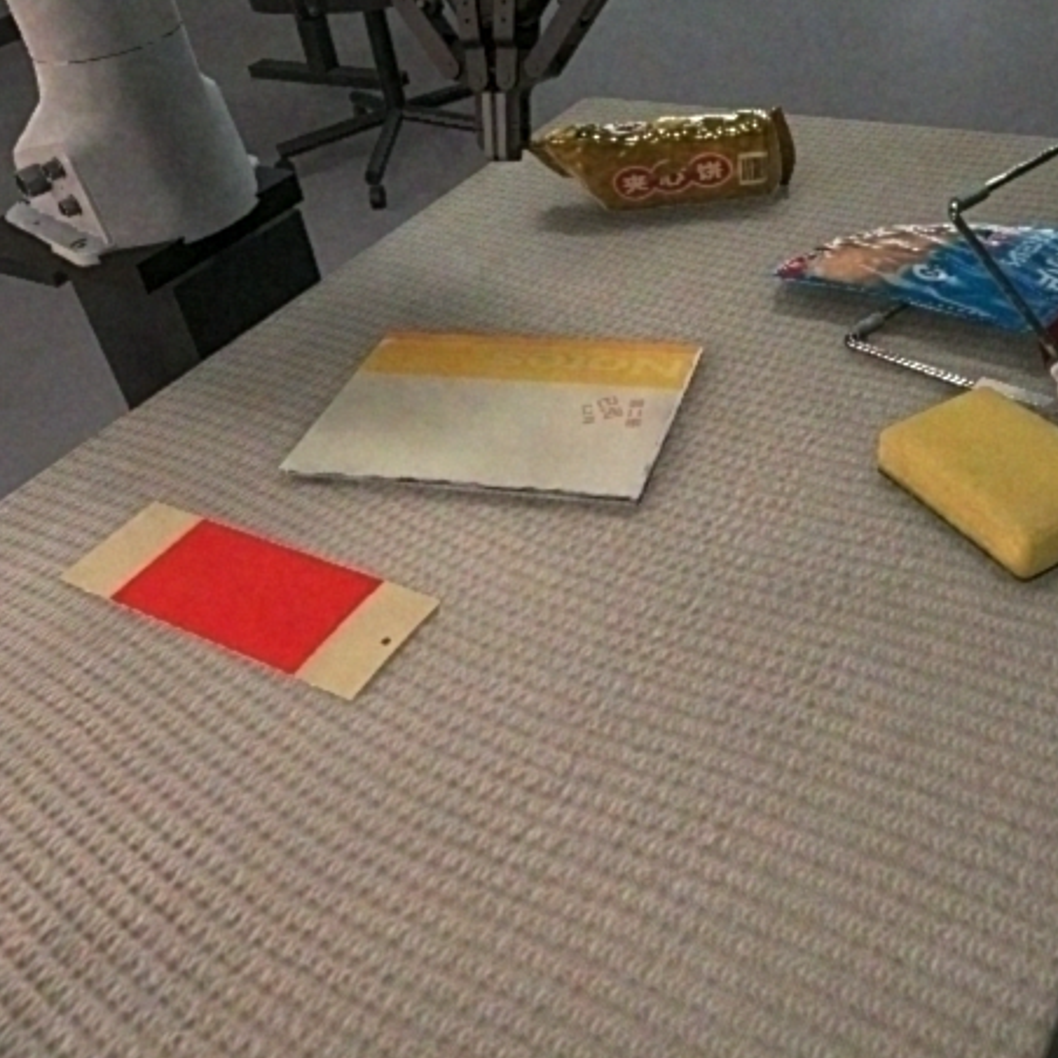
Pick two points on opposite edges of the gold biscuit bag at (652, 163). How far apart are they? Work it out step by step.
True span ≈ 18.2 cm
Endpoints: (555, 172), (795, 150)
Span in pixels = √((795 − 555)² + (172 − 150)²) = 241 px
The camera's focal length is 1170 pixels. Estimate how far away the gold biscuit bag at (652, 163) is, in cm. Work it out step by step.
Distance = focal length × true span ÷ span in pixels = 1170 × 18.2 ÷ 241 = 88.4 cm
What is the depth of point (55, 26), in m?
0.809
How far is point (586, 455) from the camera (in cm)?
62.9
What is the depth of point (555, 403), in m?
0.676
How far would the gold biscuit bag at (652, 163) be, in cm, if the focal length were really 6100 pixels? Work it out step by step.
Distance = focal length × true span ÷ span in pixels = 6100 × 18.2 ÷ 241 = 460.7 cm
